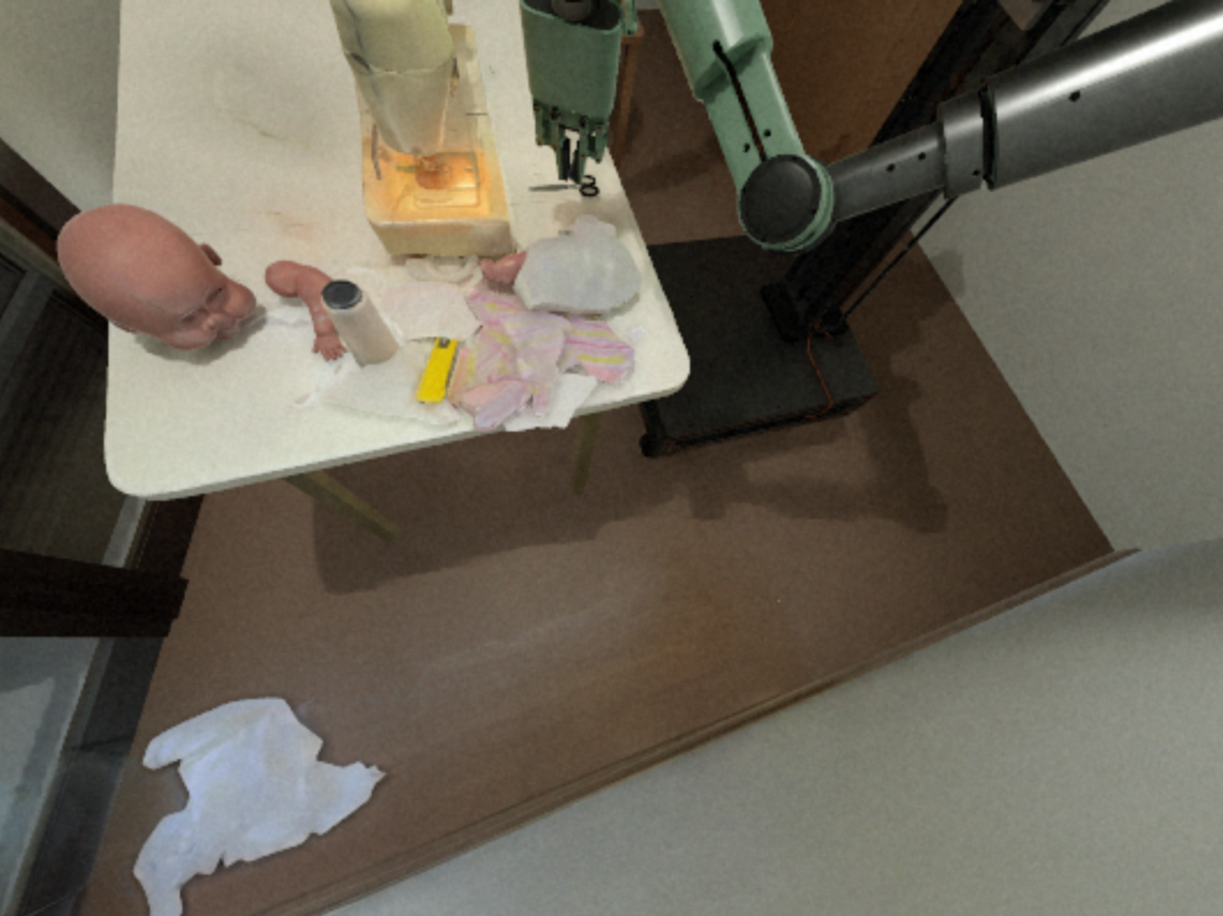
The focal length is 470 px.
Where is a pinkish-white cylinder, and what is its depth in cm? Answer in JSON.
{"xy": [338, 296], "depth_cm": 48.5}
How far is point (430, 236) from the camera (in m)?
0.621
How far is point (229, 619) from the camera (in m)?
1.109
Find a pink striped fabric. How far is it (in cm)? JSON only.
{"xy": [527, 342], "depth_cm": 62.3}
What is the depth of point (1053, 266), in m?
1.536
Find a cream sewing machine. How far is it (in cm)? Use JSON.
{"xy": [414, 178], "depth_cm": 61.6}
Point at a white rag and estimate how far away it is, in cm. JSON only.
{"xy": [229, 760], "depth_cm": 99.9}
